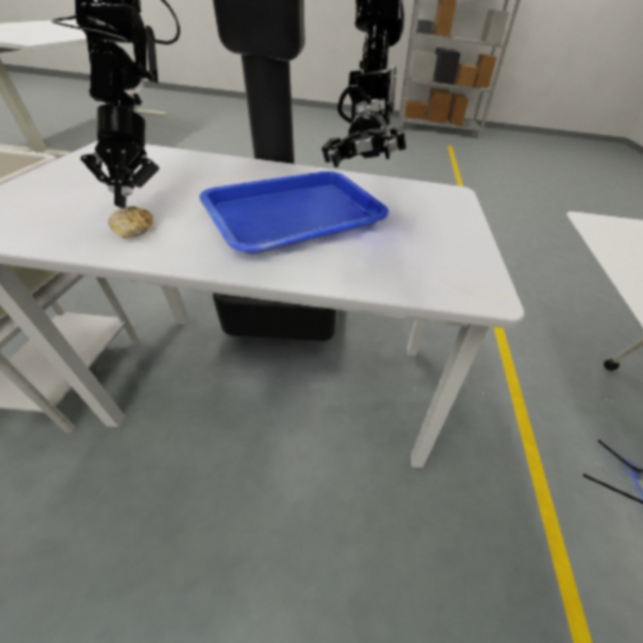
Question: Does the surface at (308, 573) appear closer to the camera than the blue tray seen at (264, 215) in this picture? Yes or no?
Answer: No

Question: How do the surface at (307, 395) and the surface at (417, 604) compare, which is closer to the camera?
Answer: The surface at (417, 604)

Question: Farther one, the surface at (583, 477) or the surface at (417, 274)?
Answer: The surface at (583, 477)

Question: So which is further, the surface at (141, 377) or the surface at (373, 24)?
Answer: The surface at (141, 377)

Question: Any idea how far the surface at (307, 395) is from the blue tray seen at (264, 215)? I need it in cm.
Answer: 75.7 cm

